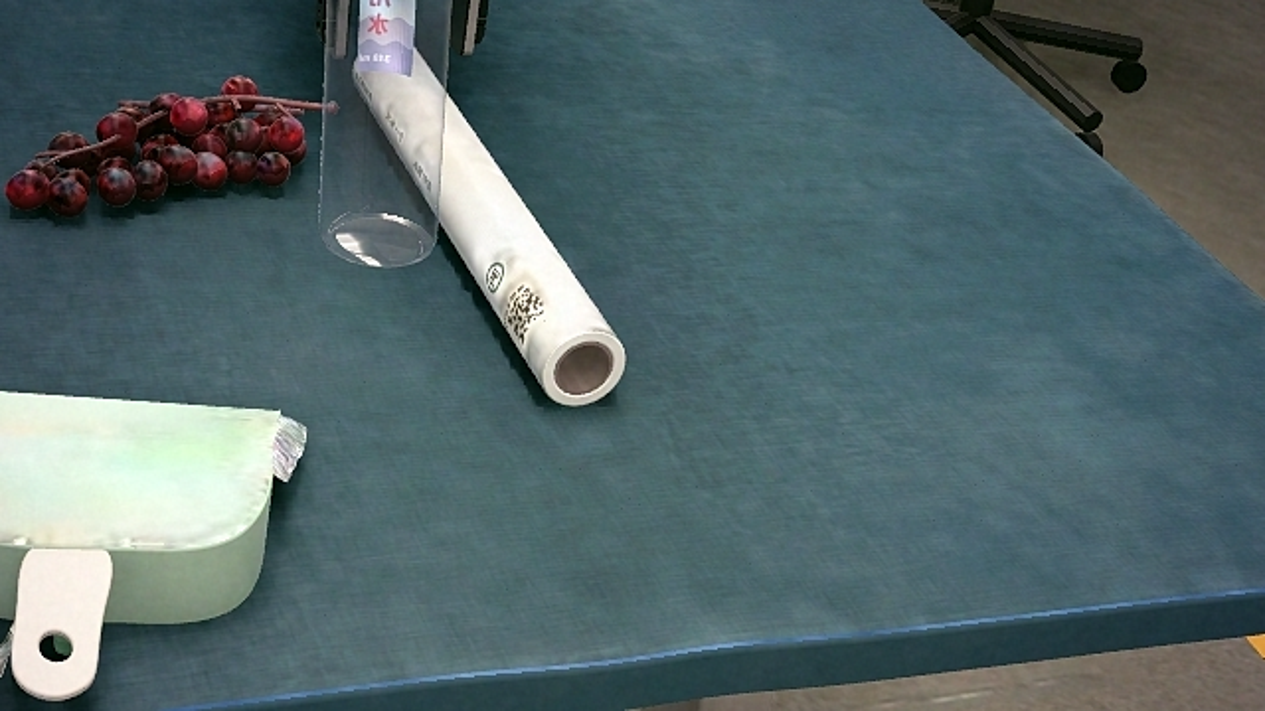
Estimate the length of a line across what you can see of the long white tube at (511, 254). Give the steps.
True size ≈ 3.9 cm
Edge pixels: (474, 279), (544, 233)
Size in the image = sqrt((544 - 474)^2 + (279 - 233)^2) = 84 px
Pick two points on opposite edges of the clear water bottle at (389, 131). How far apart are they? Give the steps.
True size ≈ 5.5 cm
Edge pixels: (322, 129), (442, 134)
Size in the image = sqrt((442 - 322)^2 + (134 - 129)^2) = 120 px
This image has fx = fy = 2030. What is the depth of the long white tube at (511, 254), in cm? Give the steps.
Distance = focal length * true size / size in the image = 2030 * 3.9 / 84 = 94.2 cm
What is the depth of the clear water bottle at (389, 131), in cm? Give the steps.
Distance = focal length * true size / size in the image = 2030 * 5.5 / 120 = 93.0 cm
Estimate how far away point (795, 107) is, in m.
1.191
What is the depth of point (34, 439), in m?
0.759
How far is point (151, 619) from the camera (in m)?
0.719
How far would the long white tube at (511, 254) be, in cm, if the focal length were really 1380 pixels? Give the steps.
Distance = focal length * true size / size in the image = 1380 * 3.9 / 84 = 64.1 cm
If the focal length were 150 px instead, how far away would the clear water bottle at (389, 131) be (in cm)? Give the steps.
Distance = focal length * true size / size in the image = 150 * 5.5 / 120 = 6.9 cm
